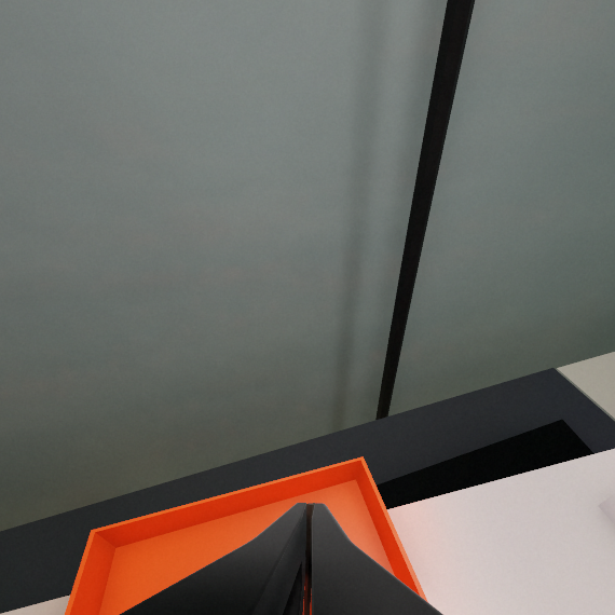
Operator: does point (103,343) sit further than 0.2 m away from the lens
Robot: Yes.
